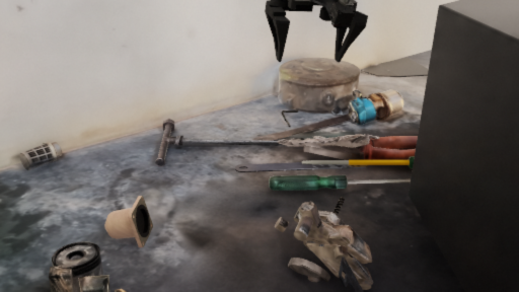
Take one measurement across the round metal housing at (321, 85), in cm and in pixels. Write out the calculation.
Physical size ≈ 14.5 cm
Edge pixels: (278, 83), (357, 87)
Size in pixels = √((357 − 278)² + (87 − 83)²) = 79 px
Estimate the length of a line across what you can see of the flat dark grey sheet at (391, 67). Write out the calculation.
Physical size ≈ 14.0 cm
Edge pixels: (366, 67), (425, 67)
Size in pixels = 425 − 366 = 59 px
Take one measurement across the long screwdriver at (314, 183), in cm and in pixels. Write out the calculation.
Physical size ≈ 16.4 cm
Edge pixels: (268, 183), (393, 183)
Size in pixels = 393 − 268 = 125 px
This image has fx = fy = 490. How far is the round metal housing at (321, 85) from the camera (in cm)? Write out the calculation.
Depth = focal length × physical size / size in pixels = 490 × 14.5 / 79 = 89.9 cm
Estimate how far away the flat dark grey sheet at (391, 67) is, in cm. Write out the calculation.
Depth = focal length × physical size / size in pixels = 490 × 14.0 / 59 = 116.3 cm
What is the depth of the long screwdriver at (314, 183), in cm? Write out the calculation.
Depth = focal length × physical size / size in pixels = 490 × 16.4 / 125 = 64.3 cm
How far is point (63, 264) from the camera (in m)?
0.45
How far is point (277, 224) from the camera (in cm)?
51.1
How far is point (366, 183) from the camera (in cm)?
64.4
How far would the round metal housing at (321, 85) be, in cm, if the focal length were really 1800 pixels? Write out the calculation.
Depth = focal length × physical size / size in pixels = 1800 × 14.5 / 79 = 330.4 cm
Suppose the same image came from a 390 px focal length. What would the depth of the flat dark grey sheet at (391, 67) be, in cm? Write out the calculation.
Depth = focal length × physical size / size in pixels = 390 × 14.0 / 59 = 92.5 cm
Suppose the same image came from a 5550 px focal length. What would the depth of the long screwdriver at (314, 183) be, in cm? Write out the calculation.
Depth = focal length × physical size / size in pixels = 5550 × 16.4 / 125 = 728.2 cm
